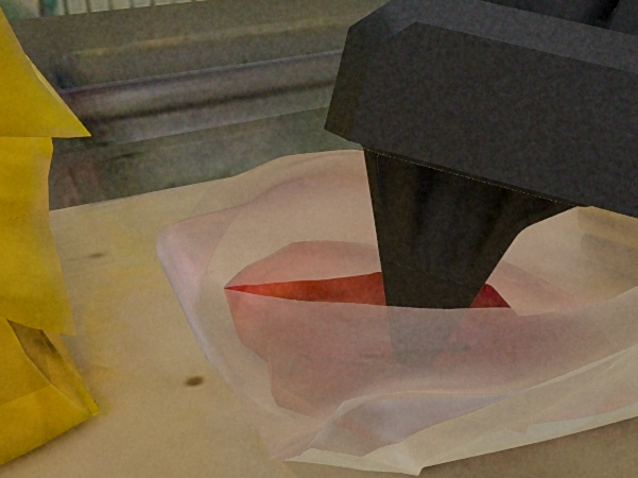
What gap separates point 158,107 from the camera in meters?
0.538

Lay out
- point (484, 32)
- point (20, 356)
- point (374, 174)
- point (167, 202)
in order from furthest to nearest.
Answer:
point (167, 202) > point (20, 356) > point (374, 174) > point (484, 32)

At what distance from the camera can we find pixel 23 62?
0.214m

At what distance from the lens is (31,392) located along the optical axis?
23.5cm

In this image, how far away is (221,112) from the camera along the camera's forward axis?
0.566 metres

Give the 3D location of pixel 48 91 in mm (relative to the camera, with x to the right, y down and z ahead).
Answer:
(-80, -43, 221)

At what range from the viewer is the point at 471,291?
0.210 metres

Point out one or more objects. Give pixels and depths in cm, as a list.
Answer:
- translucent plastic bag [426, 372]: 19.5 cm

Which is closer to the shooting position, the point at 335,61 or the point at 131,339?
the point at 131,339

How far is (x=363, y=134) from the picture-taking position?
0.132m

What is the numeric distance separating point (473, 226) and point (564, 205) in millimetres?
25

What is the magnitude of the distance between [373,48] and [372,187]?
73 millimetres

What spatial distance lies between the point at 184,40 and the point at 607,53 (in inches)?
19.78

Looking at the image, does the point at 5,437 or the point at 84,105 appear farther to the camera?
the point at 84,105

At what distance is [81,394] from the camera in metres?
0.261

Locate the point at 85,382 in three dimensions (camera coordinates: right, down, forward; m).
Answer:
(-0.086, 0.053, 0.276)

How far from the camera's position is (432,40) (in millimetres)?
126
